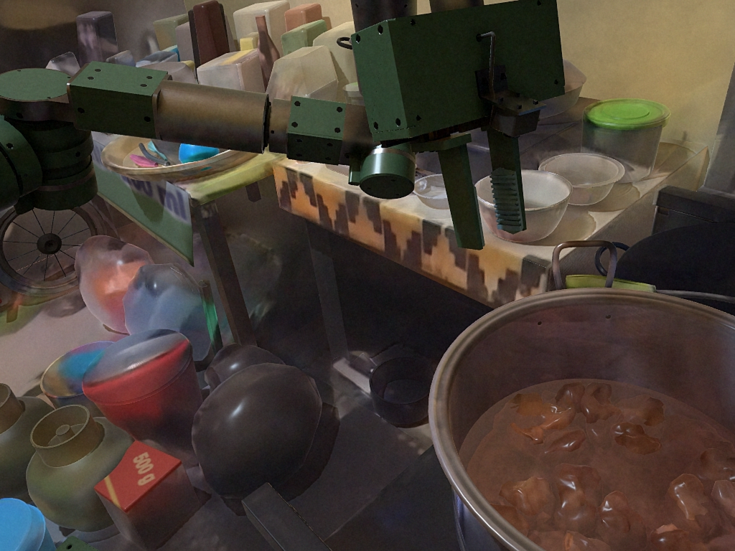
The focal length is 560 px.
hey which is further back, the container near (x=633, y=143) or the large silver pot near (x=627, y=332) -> The container.
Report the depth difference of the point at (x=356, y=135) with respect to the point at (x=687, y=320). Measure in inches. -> Around 4.2 in.
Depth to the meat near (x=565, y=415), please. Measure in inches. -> Around 20.9 in.
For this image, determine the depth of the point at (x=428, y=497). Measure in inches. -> Around 24.0 in.
